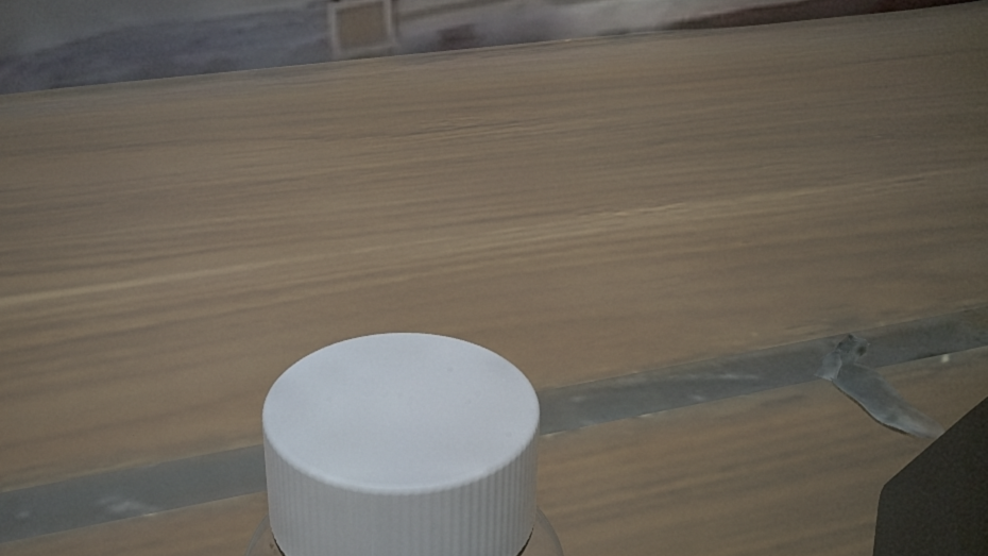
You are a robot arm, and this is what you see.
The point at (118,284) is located 27.5 cm from the end effector's fingertips.
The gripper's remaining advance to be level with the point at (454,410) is 6.2 cm.
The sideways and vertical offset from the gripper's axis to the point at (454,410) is 0.4 cm to the right and 1.4 cm down.
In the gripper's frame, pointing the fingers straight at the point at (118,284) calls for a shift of 9.2 cm to the left and 5.4 cm down.
